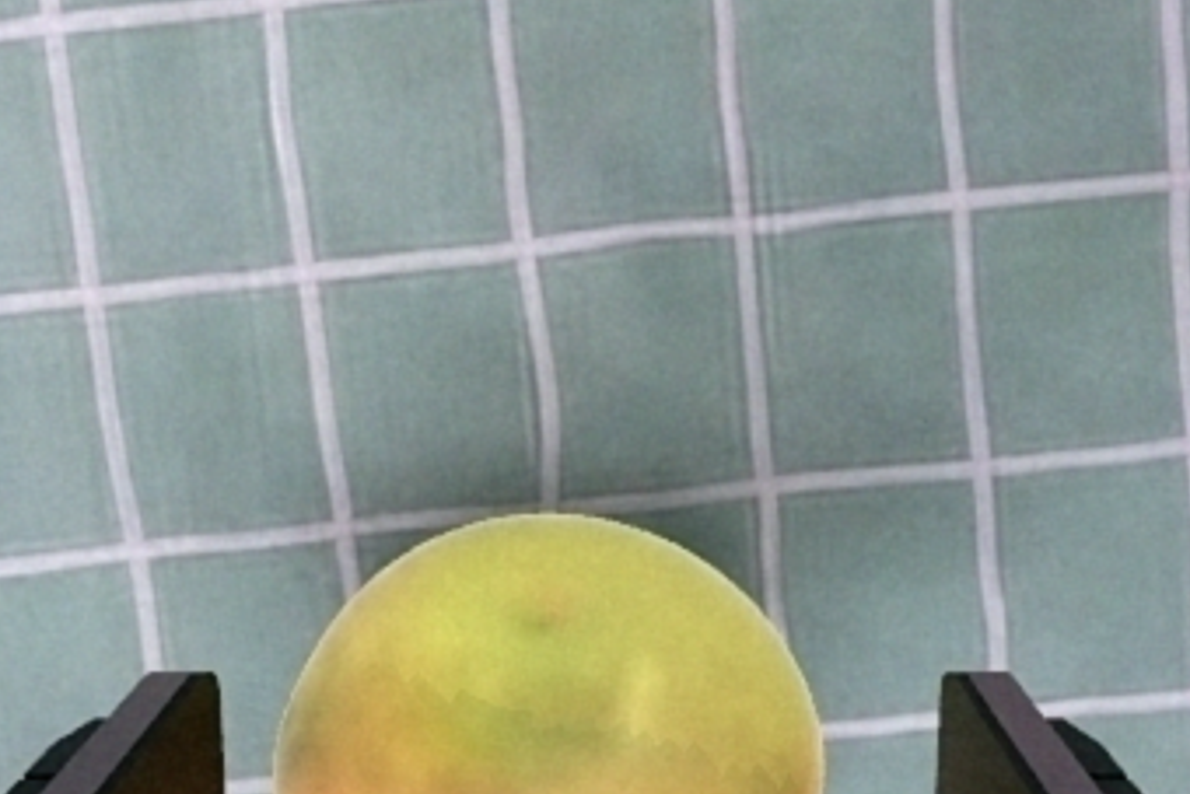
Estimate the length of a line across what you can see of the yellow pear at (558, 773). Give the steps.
True span ~ 7.0 cm
Opposite edges: (273, 773), (821, 773)
Span in the image = 821 - 273 = 548 px
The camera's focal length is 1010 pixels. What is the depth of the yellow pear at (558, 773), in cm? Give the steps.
Depth = focal length * true span / span in the image = 1010 * 7.0 / 548 = 12.9 cm
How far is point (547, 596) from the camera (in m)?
0.14
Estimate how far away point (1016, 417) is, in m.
0.18
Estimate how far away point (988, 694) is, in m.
0.11
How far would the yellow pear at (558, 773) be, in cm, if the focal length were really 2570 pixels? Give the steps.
Depth = focal length * true span / span in the image = 2570 * 7.0 / 548 = 32.8 cm
